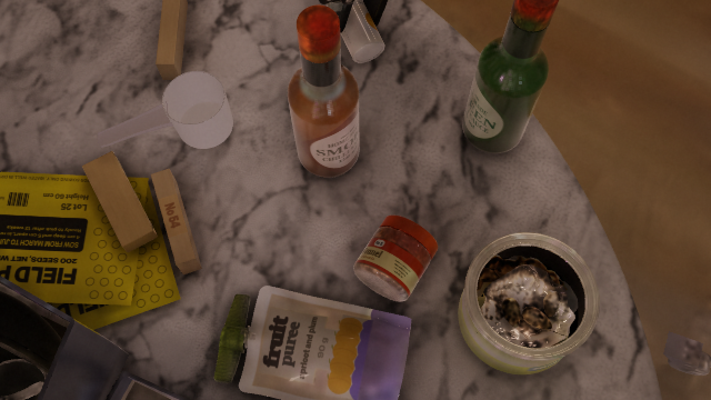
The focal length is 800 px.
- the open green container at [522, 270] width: 4 inches.
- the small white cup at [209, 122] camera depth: 23 inches.
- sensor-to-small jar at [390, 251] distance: 22 inches.
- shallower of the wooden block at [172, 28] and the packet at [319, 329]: The packet.
